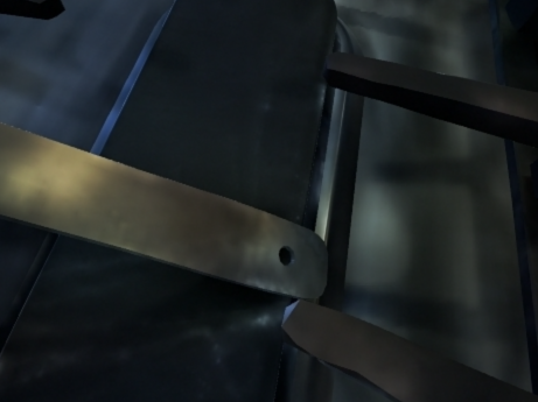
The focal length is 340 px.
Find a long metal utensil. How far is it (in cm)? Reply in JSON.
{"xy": [159, 210], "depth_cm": 7.0}
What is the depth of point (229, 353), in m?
0.088
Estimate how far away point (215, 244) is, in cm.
7.9
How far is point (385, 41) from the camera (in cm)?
18.7
